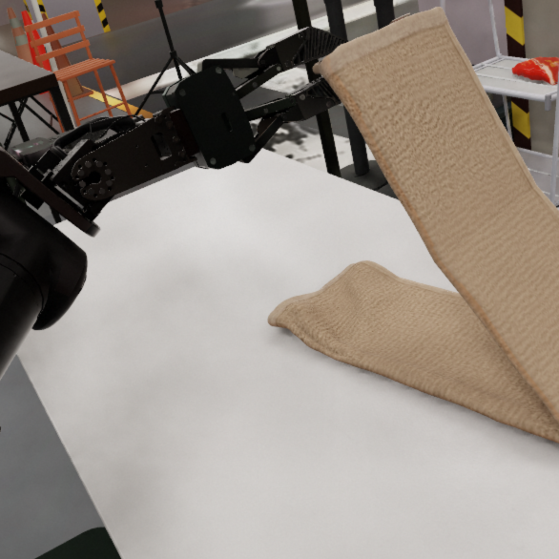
<question>Between the long beige towel at 395,84 and pixel 291,263, how much farther out is the latter?</question>
<answer>Approximately 15.6 in.</answer>
<question>Between pixel 200,462 and the rack at 555,173, how much farther out is the latter?</question>
<answer>Approximately 65.9 in.</answer>
<question>Between pixel 507,242 and pixel 383,345, how much farther out is the latter?</question>
<answer>Approximately 5.5 in.</answer>
<question>Between pixel 284,426 and pixel 58,543, how much farther out is the latter?</question>
<answer>Approximately 40.0 in.</answer>
<question>how far away is pixel 72,134 from the camera in this shot</question>
<answer>Approximately 23.3 in.</answer>
<question>Not the pixel distance, the real one: how far is the rack at 555,173 from pixel 284,426?</question>
<answer>Approximately 76.9 in.</answer>
